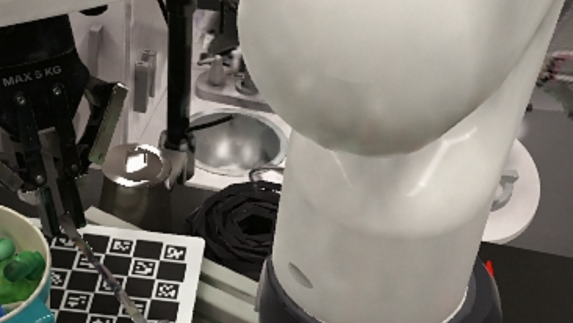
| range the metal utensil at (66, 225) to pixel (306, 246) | 29.2 cm. |
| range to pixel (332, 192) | 49.9 cm. |
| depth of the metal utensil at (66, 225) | 76.1 cm. |
